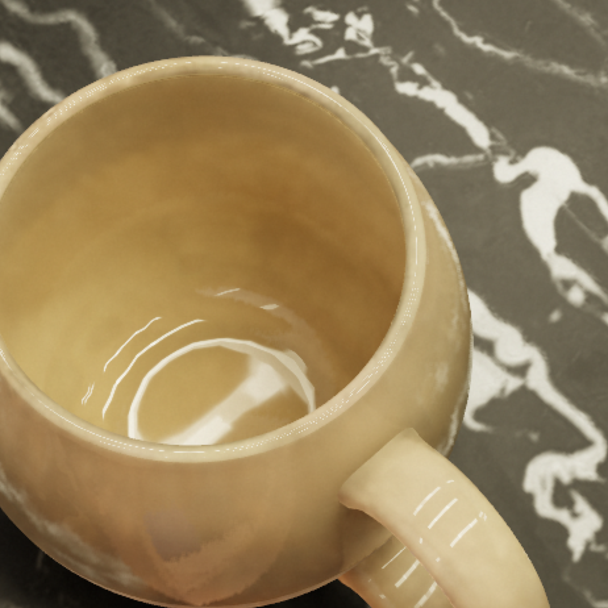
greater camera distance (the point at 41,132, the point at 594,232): the point at 594,232
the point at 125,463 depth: 19 inches
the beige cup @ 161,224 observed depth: 22 inches
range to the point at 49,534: 20 inches
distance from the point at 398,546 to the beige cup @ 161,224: 4 inches
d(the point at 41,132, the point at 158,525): 3 inches
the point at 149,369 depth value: 22 inches
